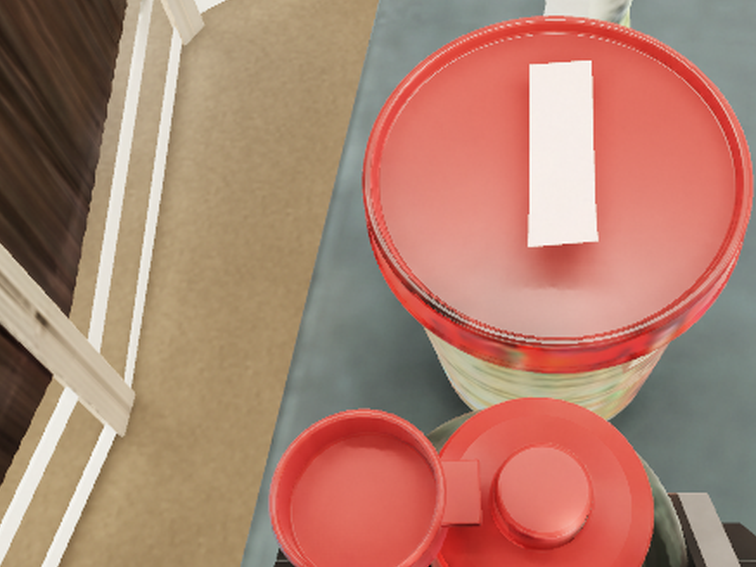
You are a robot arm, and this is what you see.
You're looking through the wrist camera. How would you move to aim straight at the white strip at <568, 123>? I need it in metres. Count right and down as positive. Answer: (+0.023, -0.044)
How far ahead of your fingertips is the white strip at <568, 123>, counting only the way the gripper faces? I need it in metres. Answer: 0.161
